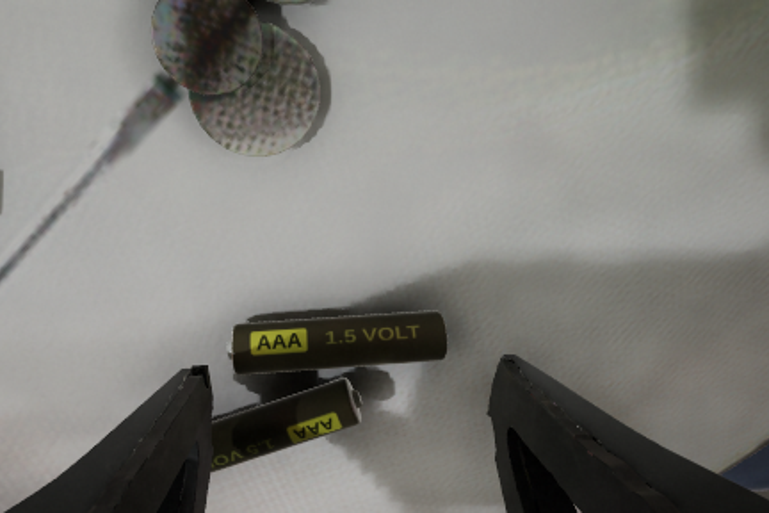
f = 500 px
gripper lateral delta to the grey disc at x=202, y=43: 2.4 cm left
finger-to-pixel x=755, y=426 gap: 11.0 cm
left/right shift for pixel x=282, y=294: 1.4 cm left
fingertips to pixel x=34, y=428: 7.3 cm
